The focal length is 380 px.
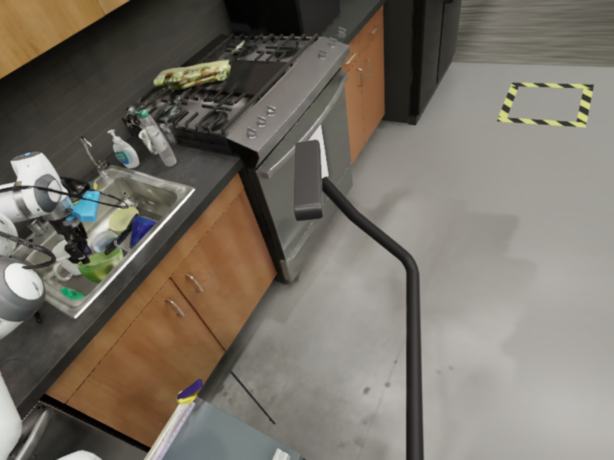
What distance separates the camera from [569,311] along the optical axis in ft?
5.561

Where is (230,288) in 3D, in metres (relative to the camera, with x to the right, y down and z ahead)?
(-0.325, 0.247, 1.562)

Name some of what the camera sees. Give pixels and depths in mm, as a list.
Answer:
- clear dish soap bottle [147,120]: 1252 mm
- cabinet door [244,259]: 1597 mm

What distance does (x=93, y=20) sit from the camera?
1.064 m

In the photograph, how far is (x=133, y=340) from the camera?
114.6 cm

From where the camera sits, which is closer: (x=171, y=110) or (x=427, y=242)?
(x=171, y=110)

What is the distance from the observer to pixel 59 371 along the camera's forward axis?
36.01 inches

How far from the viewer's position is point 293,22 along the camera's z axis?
176.6 cm

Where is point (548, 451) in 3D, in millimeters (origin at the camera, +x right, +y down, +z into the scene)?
(818, 761, 1383)

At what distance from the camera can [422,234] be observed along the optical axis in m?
2.081

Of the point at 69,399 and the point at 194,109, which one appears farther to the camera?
the point at 194,109

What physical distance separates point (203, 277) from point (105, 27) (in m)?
1.039

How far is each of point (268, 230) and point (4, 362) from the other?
1.022 m

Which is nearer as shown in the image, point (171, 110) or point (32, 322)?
point (32, 322)

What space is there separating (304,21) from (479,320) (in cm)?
156.2

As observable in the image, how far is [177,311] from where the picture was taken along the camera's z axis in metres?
1.301

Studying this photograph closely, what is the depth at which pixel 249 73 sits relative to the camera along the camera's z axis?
1575 millimetres

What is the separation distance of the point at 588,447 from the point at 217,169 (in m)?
1.589
